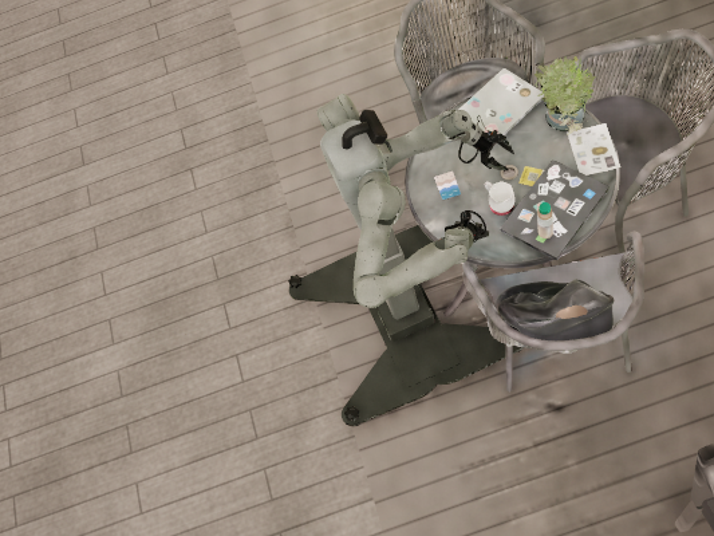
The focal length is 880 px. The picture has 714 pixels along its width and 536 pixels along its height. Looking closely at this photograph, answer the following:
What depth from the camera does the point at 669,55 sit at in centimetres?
353.2

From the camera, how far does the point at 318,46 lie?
4.82m

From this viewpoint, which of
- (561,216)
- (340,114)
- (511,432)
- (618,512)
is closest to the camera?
(340,114)

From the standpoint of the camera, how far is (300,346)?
13.063 ft

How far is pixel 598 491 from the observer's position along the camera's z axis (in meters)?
3.42

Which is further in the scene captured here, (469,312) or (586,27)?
(586,27)

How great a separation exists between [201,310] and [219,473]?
0.80 meters

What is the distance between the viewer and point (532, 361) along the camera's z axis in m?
3.72

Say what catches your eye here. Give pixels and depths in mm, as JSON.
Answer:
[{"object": "white mug", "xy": [500, 204], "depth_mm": 3183}, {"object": "black laptop", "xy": [559, 185], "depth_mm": 3231}, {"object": "white sticker card", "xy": [600, 158], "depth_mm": 3278}, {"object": "chair", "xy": [645, 154], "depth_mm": 3600}, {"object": "potted green plant", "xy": [571, 117], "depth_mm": 3301}]

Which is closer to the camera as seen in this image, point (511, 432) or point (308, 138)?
point (511, 432)

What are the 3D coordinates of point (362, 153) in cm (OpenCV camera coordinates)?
(1.7, -36.4, 279.0)

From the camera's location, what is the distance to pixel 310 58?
15.704ft

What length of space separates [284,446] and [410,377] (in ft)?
2.03

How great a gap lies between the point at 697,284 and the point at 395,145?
1514 millimetres

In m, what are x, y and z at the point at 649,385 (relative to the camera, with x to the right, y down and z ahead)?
(1.196, 0.480, 3.573)

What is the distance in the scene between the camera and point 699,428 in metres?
3.45

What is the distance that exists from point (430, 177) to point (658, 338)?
1.20 m

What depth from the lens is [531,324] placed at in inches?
113.58
